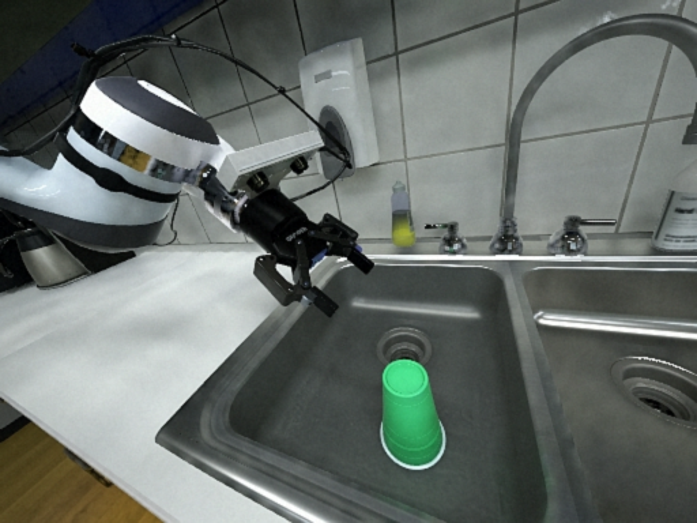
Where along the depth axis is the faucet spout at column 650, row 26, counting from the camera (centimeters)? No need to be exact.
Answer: 27
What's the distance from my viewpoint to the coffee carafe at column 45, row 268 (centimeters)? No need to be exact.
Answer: 87
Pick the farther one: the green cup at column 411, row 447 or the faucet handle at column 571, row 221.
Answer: faucet handle
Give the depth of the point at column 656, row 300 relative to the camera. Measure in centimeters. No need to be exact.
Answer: 42
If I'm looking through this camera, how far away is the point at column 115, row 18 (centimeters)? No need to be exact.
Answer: 59
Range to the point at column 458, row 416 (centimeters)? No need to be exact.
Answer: 38
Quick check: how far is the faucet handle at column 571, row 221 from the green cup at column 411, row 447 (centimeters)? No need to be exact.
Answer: 46
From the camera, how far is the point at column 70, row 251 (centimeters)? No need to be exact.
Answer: 89
